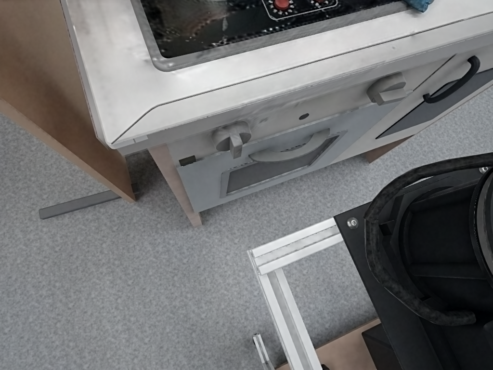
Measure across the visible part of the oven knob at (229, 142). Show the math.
Real size ≈ 3.8 cm
Endpoints: (215, 147), (251, 135)
Apparent size = √((251 − 215)² + (147 − 135)²) = 38 px
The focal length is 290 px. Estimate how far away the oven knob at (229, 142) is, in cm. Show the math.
Depth = focal length × real size ÷ apparent size = 290 × 3.8 ÷ 38 = 29.0 cm
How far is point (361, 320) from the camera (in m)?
0.852
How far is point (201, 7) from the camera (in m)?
0.246
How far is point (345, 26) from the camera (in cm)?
26.2
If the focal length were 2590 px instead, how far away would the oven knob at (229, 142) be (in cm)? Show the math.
Depth = focal length × real size ÷ apparent size = 2590 × 3.8 ÷ 38 = 259.0 cm
